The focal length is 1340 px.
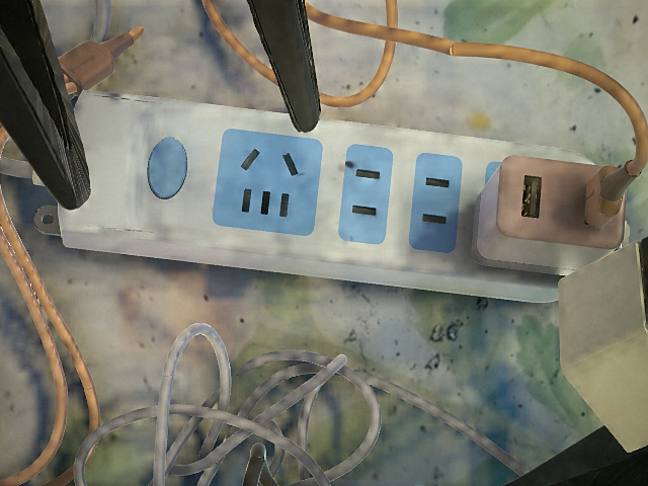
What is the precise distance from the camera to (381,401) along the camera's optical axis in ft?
1.530

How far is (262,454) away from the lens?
0.288 metres

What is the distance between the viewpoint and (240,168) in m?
0.450

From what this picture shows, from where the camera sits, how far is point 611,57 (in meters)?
0.501

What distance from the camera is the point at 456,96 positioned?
492mm

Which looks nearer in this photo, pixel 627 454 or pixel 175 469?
pixel 627 454

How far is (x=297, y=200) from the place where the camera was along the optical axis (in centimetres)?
44.9

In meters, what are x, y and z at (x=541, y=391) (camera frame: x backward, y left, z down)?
(-0.472, -0.076, 0.052)

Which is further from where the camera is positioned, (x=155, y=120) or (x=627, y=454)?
(x=155, y=120)

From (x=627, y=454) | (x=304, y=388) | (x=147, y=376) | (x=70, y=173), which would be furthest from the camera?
(x=147, y=376)

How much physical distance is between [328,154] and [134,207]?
6.8cm

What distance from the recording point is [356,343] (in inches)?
18.49

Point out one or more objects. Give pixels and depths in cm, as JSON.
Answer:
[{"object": "gray charging cable", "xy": [213, 465], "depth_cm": 44.7}, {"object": "orange charging cable", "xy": [420, 39], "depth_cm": 35.3}, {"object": "pink plug", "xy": [566, 236], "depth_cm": 40.7}]

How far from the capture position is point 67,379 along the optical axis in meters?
0.458

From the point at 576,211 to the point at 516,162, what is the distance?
23 millimetres

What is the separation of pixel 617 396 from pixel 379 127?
0.204 meters

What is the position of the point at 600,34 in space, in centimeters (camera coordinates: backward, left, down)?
(-50.3, -10.4, -7.8)

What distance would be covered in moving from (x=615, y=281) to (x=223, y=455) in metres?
0.198
